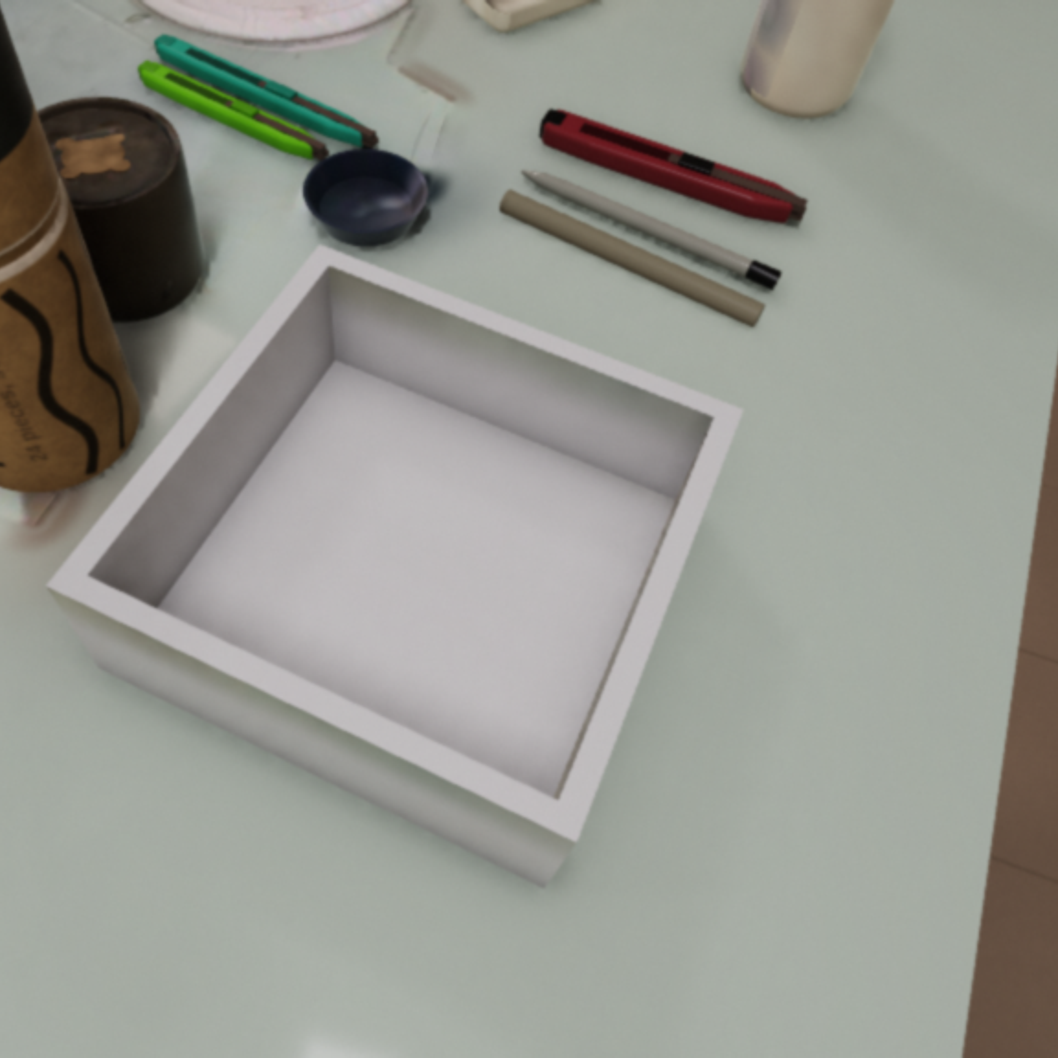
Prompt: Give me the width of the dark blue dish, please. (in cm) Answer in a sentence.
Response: To fit around the dark blue dish, the fingers should spread 5.6 cm.

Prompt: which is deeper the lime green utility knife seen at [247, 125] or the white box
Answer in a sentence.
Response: Of the lime green utility knife seen at [247, 125] and the white box, the more distant from the viewpoint is the lime green utility knife.

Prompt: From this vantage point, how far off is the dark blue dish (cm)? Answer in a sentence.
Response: The z-distance from the camera to the dark blue dish is 45.4 cm.

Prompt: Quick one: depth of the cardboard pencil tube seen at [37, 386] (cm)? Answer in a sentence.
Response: Seen from the camera, the cardboard pencil tube seen at [37, 386] lies at a depth of 31.1 cm.

